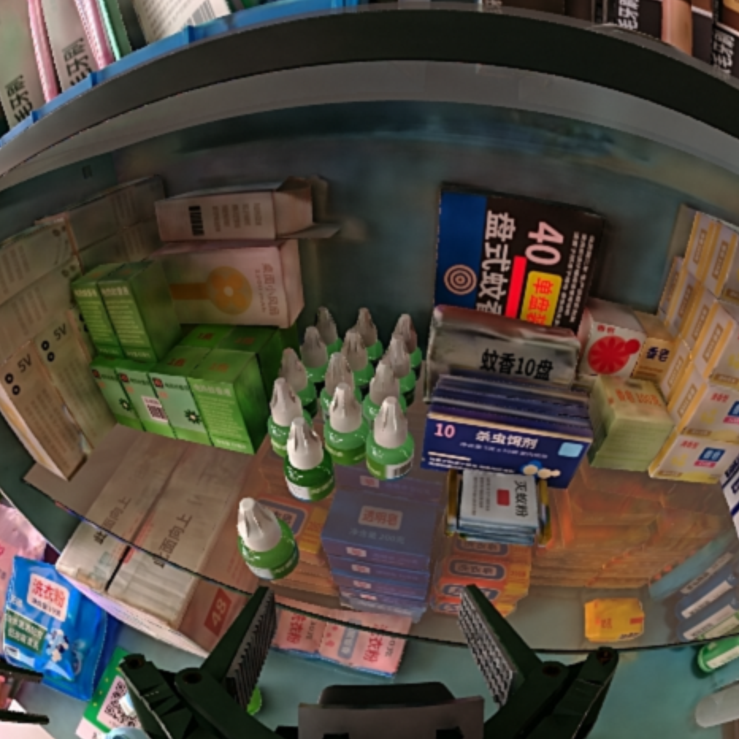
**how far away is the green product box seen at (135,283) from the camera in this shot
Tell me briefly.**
271 mm.

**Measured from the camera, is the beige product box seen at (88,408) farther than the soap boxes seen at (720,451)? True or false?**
True.

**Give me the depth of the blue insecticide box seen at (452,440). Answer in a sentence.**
The blue insecticide box seen at (452,440) sits about 293 mm away.

